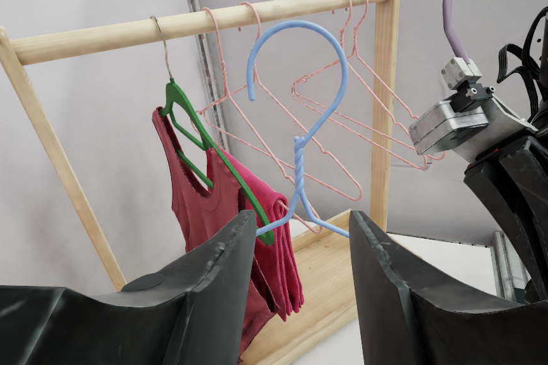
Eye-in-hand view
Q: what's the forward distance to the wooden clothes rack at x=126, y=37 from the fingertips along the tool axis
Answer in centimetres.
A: 28.7 cm more.
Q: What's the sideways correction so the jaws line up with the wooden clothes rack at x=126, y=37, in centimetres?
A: Should be 19.4 cm to the left.
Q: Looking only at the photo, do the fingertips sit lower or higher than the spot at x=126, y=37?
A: In the photo, the fingertips appear lower than the spot at x=126, y=37.
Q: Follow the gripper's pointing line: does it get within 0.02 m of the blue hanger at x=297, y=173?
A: Nope
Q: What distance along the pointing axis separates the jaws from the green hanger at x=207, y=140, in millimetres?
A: 209 mm.
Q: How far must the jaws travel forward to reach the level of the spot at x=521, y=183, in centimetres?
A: Still 7.2 cm.
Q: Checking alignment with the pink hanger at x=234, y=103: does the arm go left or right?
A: Looks like left.
